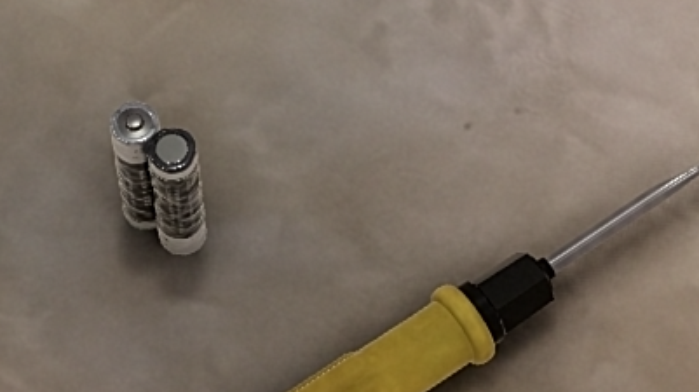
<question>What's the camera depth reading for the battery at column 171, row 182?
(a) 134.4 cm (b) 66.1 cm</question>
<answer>(b) 66.1 cm</answer>
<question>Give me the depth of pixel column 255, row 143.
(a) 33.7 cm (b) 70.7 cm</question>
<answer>(b) 70.7 cm</answer>
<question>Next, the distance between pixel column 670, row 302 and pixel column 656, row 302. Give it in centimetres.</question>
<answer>0.3 cm.</answer>
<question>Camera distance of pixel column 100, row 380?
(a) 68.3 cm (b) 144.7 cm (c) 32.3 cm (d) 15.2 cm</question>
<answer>(a) 68.3 cm</answer>
